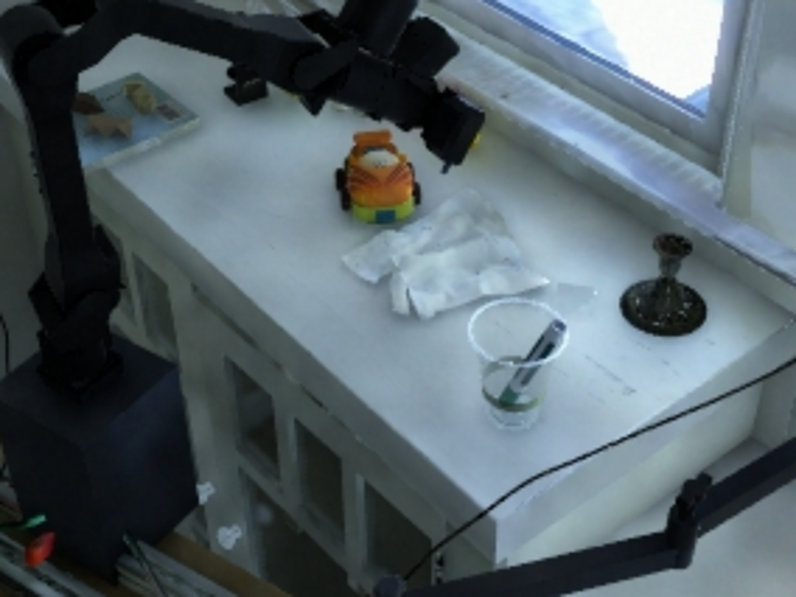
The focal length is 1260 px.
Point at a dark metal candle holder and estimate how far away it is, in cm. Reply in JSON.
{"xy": [668, 292], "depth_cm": 135.2}
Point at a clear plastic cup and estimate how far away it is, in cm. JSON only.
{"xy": [508, 379], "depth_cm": 118.7}
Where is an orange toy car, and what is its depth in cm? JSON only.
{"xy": [379, 172], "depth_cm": 149.8}
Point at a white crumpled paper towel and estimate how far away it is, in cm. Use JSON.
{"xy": [469, 208], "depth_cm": 152.1}
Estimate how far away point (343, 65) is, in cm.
121.1
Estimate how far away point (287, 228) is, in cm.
151.1
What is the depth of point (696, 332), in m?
1.352
